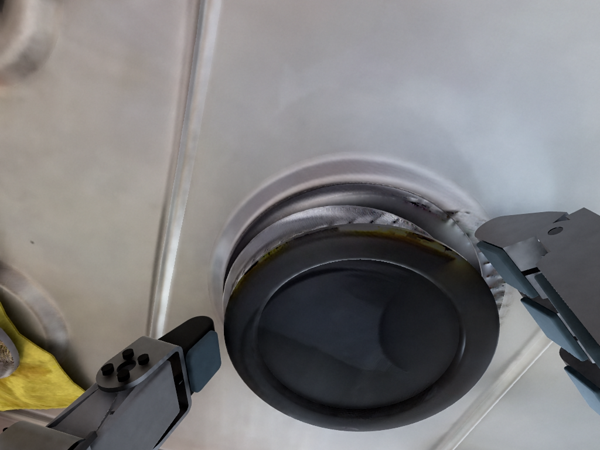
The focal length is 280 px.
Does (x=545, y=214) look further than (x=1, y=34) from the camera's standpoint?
No

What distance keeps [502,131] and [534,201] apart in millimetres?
41

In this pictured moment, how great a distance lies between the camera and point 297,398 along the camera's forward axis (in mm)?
158

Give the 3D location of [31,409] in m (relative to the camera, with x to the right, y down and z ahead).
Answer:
(-0.231, 0.159, 0.244)

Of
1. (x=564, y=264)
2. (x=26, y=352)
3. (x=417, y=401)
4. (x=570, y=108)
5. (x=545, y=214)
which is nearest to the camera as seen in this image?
(x=564, y=264)

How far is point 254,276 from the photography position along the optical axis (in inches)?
4.91

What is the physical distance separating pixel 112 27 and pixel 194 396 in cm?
24.2

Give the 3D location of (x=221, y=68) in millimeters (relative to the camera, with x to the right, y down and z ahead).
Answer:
(-37, -72, 131)

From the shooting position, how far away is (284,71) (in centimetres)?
12.9

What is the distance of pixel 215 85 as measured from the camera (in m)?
0.134

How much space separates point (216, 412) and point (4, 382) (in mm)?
153

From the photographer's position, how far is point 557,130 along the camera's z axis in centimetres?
12.8

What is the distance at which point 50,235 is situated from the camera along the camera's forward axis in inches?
6.85

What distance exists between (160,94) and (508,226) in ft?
0.538

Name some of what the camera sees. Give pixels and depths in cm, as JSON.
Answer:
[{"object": "large black burner cap", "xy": [412, 334], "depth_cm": 13.6}]

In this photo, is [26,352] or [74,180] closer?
[74,180]

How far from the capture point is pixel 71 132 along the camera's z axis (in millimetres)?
149

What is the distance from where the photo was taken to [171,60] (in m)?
0.132
